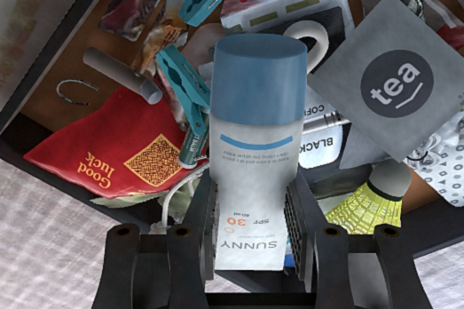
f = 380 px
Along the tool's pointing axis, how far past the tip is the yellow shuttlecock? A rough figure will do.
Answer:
About 6 centimeters
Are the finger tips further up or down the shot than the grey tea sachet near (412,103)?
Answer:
Down
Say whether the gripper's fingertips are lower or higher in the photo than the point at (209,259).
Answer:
Higher
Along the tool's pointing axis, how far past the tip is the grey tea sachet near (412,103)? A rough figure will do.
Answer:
About 4 centimeters
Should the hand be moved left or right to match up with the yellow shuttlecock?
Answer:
Right
